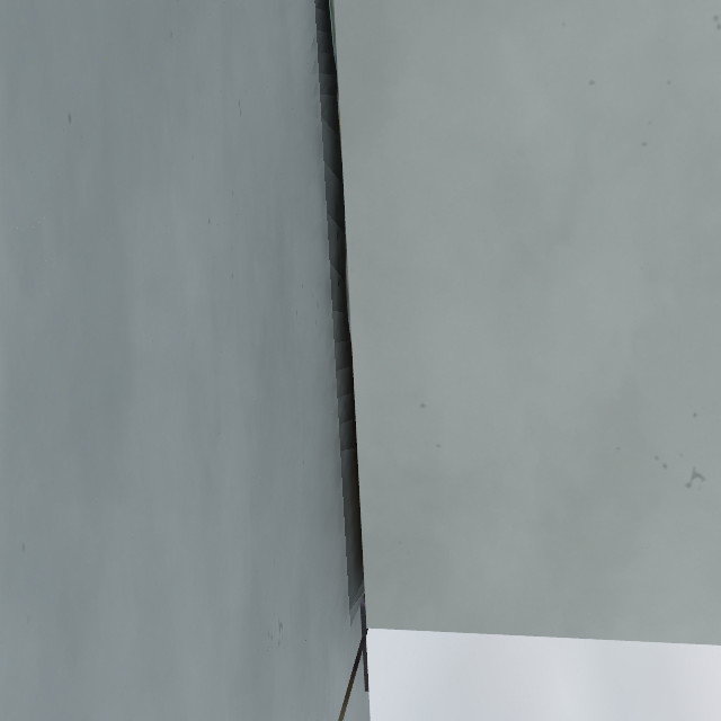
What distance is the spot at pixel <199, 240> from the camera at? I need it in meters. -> 1.61 m
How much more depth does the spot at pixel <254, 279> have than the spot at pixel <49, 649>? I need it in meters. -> 0.66 m
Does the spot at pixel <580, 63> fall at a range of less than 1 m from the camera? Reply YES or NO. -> NO
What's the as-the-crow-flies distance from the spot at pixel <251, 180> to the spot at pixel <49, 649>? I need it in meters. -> 0.78 m
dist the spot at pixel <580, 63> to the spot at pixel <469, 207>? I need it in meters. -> 0.27 m
